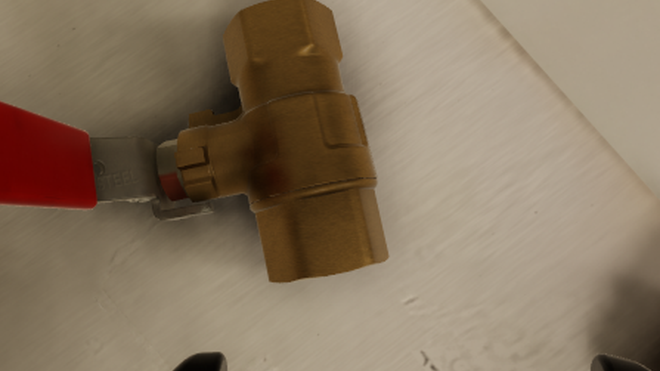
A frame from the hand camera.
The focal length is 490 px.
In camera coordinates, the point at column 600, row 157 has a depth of 0.139 meters.
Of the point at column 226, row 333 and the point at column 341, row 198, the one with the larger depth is the point at column 226, row 333.
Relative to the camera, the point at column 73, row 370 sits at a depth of 0.124 meters.
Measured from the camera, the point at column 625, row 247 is 0.139 meters away.
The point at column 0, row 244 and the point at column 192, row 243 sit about 0.051 meters from each other.
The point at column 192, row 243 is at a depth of 0.128 meters.
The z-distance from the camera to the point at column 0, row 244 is 0.123 meters.
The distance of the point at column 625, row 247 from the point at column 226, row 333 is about 0.104 meters.
